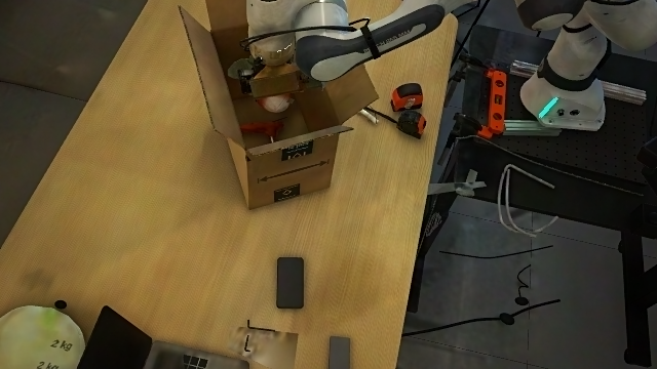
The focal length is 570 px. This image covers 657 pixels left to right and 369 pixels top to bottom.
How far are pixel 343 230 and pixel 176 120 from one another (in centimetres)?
52.5

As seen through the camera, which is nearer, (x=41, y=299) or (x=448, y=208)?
(x=41, y=299)

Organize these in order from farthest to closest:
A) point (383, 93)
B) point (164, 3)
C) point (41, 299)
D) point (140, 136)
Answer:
1. point (164, 3)
2. point (383, 93)
3. point (140, 136)
4. point (41, 299)

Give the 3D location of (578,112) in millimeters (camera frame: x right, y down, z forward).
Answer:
(635, -184, 1440)

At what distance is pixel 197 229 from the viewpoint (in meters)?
1.324

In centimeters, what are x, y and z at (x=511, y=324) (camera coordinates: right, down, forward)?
(75.4, 57.7, 233.4)

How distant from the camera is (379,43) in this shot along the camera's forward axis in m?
0.941

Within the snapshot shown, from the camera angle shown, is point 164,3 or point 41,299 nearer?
point 41,299

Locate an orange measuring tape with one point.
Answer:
(403, 95)

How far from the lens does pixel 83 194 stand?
4.415 feet

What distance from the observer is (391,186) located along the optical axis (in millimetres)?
1424

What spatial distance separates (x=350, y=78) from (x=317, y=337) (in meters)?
0.559

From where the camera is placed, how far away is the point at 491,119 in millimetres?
1469

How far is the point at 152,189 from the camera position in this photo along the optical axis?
136.7cm

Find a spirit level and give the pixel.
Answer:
(497, 86)

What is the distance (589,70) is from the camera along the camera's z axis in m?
1.332

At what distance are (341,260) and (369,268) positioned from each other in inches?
2.60

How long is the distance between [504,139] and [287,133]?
563 mm

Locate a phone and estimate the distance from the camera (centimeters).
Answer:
(292, 280), 126.8 centimeters

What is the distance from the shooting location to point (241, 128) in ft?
4.747
